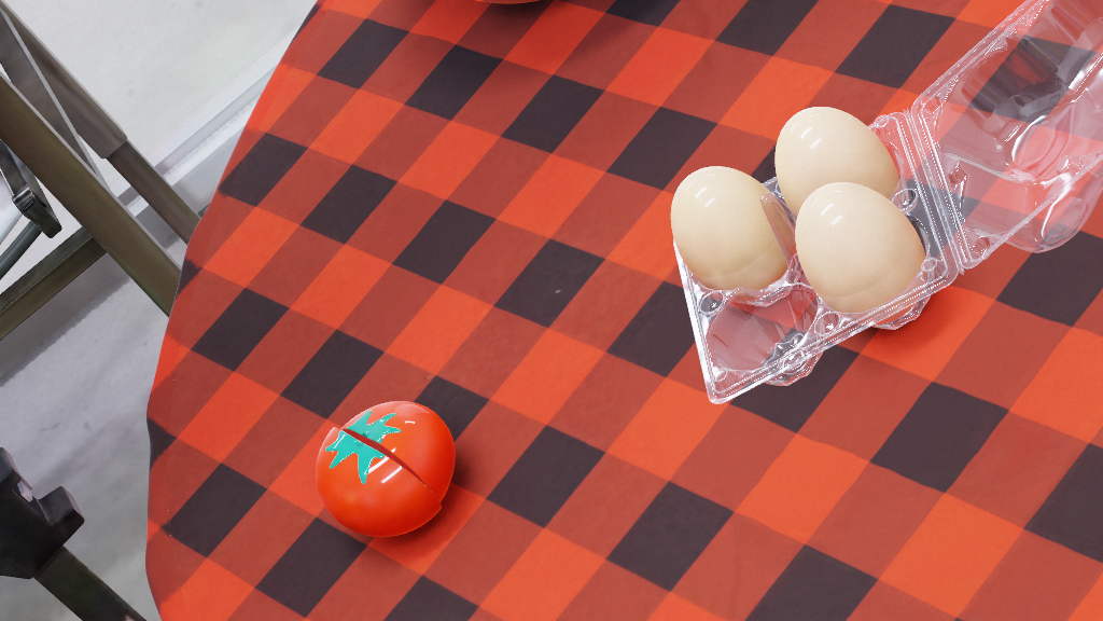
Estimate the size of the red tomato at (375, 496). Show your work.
Real size: about 5.1 cm
Endpoints: (316, 461), (422, 525)
Size in pixels = sqrt((422 - 316)^2 + (525 - 461)^2) = 124 px
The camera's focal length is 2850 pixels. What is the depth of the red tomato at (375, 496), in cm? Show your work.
Distance = focal length * real size / size in pixels = 2850 * 5.1 / 124 = 117.2 cm
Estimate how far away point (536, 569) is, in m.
1.122
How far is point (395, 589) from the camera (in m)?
1.160
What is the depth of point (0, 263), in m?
2.226
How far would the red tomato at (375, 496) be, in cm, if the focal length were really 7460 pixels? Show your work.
Distance = focal length * real size / size in pixels = 7460 * 5.1 / 124 = 306.8 cm
